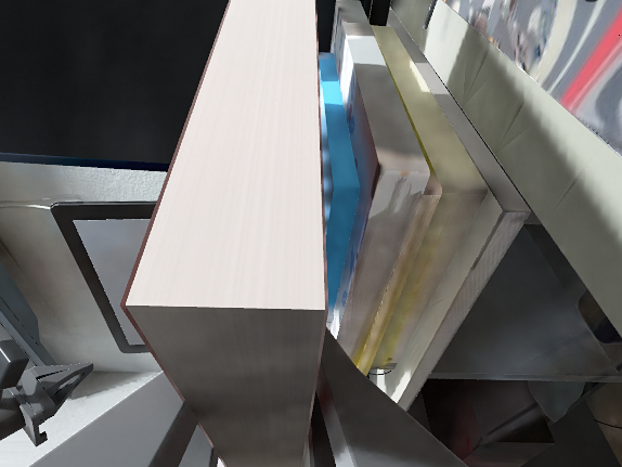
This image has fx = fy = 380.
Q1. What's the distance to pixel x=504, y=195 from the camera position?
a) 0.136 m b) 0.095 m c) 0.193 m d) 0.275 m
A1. c

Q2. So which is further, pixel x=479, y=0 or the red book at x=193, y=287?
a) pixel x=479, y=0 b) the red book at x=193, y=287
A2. a

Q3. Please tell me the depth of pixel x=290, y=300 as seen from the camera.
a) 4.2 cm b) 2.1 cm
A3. a

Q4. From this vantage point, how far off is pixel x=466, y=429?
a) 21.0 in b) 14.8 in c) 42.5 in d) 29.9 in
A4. d

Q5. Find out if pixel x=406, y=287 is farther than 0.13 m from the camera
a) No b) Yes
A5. b

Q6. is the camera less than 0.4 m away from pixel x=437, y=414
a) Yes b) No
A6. b

